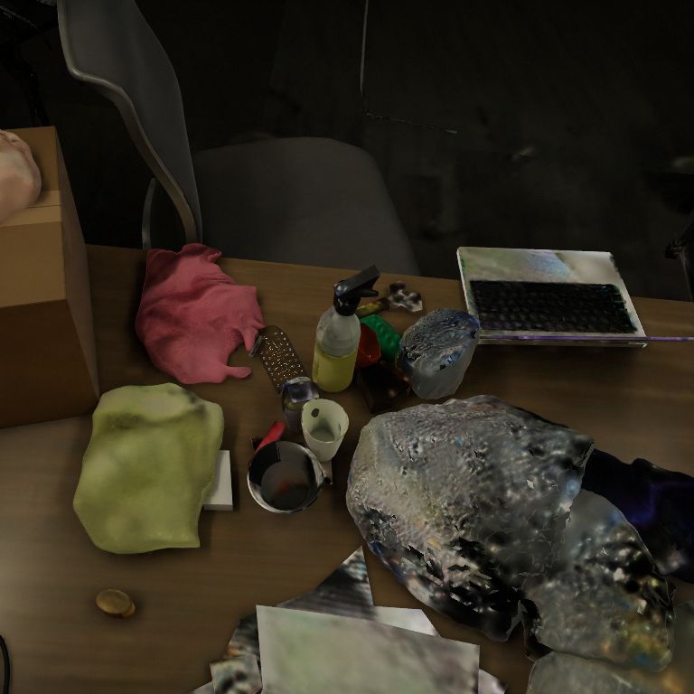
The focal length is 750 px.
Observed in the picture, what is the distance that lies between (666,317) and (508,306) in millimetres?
301

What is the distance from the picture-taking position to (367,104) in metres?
2.880

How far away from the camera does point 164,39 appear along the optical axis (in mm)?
3034

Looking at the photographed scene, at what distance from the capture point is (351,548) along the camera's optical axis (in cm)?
103.3

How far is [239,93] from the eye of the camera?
9.376ft

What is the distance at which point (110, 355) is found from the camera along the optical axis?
119.1 cm

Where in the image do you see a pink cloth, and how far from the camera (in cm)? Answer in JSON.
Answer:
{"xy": [177, 309], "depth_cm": 120.1}

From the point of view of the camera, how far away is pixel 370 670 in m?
0.913

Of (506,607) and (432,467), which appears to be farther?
(432,467)

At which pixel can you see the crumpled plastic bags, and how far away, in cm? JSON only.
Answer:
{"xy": [480, 507], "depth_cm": 96.3}

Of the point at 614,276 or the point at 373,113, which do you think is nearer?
the point at 614,276

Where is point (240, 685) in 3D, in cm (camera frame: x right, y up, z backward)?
(-12.8, -40.8, -90.0)

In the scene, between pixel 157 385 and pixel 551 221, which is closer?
pixel 157 385

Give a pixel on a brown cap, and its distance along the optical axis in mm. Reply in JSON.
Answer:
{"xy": [125, 607], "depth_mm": 931}

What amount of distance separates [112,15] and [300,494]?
820mm

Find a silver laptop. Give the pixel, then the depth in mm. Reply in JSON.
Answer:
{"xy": [580, 294], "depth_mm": 1358}

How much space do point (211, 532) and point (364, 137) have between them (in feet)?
6.683

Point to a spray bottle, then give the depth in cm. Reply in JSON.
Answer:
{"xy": [338, 369], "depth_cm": 113.2}

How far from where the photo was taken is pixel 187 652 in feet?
3.049

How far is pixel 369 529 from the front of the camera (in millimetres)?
1016

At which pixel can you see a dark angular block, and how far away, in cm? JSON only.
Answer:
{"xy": [379, 389], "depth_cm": 115.4}

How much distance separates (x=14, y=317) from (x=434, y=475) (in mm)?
572

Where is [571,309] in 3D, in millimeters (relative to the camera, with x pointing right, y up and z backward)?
(401, 67, -1331)
